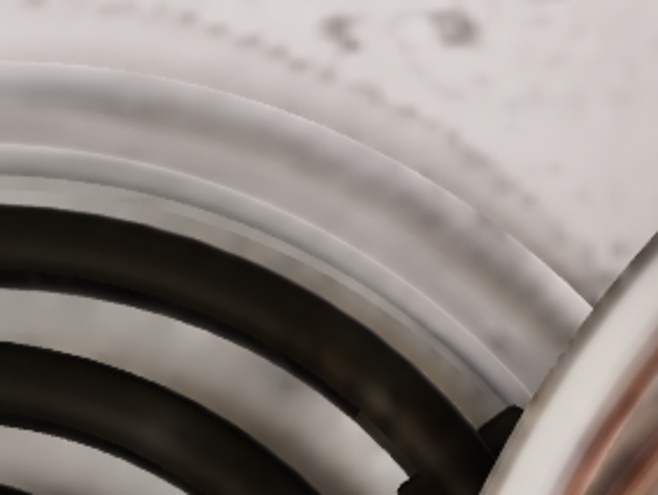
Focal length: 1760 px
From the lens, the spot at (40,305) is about one hundred forty-three millimetres away.
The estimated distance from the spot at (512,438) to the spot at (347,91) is eighty-six millimetres.
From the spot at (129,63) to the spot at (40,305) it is twenty-five millimetres.
